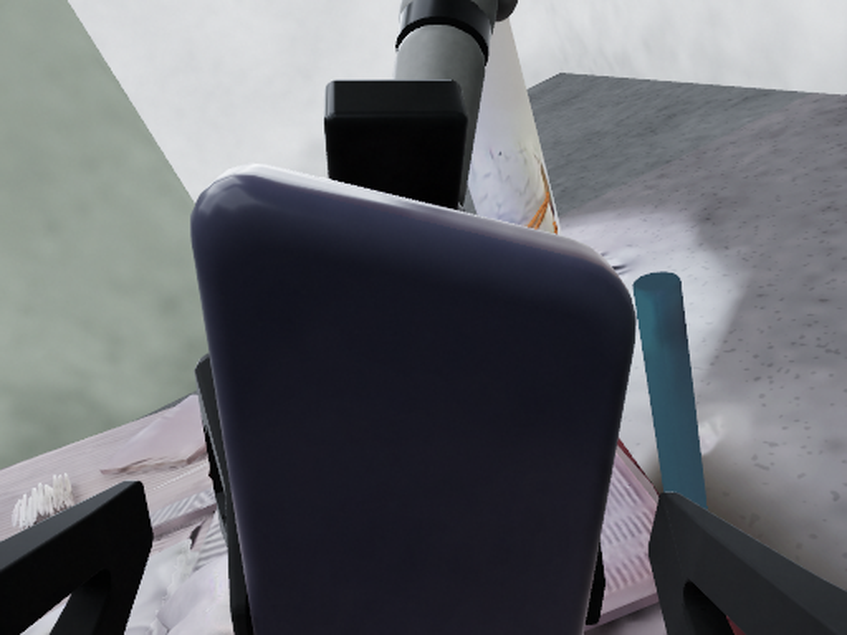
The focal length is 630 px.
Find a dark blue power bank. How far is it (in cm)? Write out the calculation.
Position in the image: (457, 488)
Opposite edges: (217, 399), (624, 399)
Size in pixels = 624 − 217 = 407 px
True size ≈ 7.5 cm
Distance from the camera = focal length × true size ÷ size in pixels = 630 × 7.5 ÷ 407 = 11.6 cm
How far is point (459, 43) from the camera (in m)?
0.40
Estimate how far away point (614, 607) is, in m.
0.34
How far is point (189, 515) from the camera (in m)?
0.60
